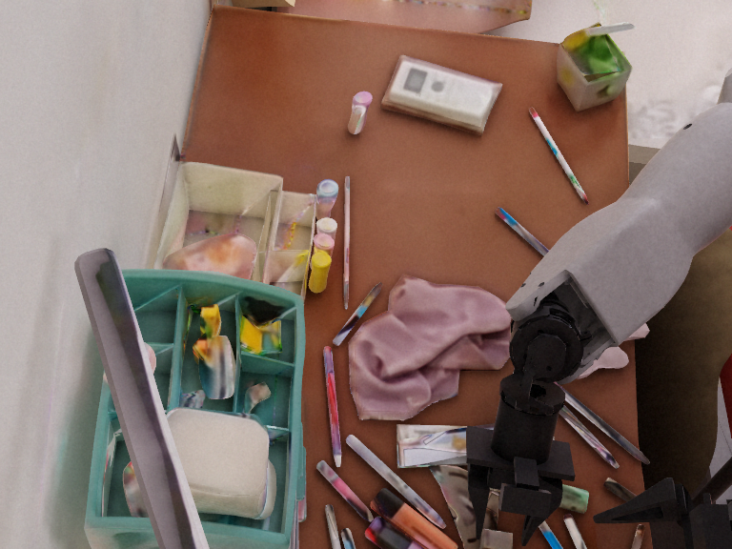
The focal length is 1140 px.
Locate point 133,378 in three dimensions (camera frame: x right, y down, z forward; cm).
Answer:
(-16.4, 7.4, 80.3)

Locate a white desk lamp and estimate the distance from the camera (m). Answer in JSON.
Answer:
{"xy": [129, 365], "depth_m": 0.805}

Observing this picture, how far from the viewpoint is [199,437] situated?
0.906 metres

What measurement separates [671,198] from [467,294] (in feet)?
0.954

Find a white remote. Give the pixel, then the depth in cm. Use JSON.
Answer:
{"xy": [411, 95], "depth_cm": 141.8}

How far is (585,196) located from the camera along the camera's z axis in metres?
1.369

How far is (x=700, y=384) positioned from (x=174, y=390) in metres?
0.638

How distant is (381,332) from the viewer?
1257 mm

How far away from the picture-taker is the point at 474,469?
3.581ft

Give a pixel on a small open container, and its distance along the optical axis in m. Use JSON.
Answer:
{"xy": [606, 66], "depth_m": 1.426}

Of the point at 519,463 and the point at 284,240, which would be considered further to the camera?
the point at 284,240

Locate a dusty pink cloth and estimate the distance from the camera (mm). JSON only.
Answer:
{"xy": [406, 343], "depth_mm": 1254}

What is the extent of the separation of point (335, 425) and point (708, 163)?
463 mm

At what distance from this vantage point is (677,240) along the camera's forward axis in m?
1.070

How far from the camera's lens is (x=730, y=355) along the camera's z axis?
51.83 inches

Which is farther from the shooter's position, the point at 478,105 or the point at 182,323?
the point at 478,105

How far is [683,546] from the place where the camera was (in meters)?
1.462

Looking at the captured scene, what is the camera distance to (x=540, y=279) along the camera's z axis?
1.046 meters

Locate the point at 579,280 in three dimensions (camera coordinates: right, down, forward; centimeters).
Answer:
(19.3, 0.6, 103.0)

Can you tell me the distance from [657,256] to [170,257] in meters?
0.511

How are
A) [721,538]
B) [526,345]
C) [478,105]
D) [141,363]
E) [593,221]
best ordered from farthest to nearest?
[478,105], [593,221], [526,345], [721,538], [141,363]
